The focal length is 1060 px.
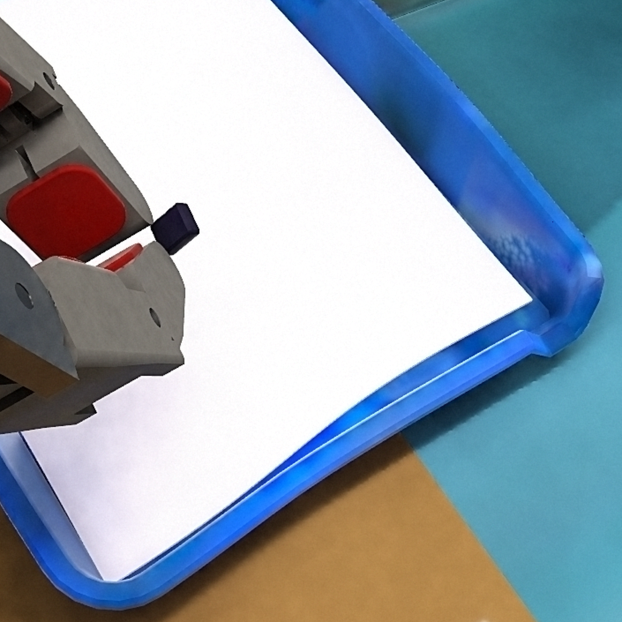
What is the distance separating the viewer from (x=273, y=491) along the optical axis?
1.141ft

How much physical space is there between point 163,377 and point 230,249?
6.5 cm

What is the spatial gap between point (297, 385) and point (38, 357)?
0.214m

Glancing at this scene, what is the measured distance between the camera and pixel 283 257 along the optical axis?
43.7cm

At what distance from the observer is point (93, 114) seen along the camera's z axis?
1.521 ft

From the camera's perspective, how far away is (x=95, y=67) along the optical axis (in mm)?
478

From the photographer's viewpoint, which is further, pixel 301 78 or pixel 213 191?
pixel 301 78

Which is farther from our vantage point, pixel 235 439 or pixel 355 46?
pixel 355 46

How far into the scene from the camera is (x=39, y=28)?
486 mm

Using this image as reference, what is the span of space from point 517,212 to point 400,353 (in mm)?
77

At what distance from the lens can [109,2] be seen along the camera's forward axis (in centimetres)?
50.1

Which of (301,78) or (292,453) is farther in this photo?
(301,78)

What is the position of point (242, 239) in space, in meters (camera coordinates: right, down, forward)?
(-0.028, -0.030, 0.439)

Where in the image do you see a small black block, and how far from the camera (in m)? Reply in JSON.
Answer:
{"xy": [178, 228], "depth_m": 0.334}

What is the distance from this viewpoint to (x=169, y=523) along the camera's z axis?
37.3 centimetres

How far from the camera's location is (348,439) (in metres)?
0.360

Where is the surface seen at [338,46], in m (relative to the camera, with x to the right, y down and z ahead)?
(0.013, -0.123, 0.491)

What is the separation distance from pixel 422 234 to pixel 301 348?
0.258ft
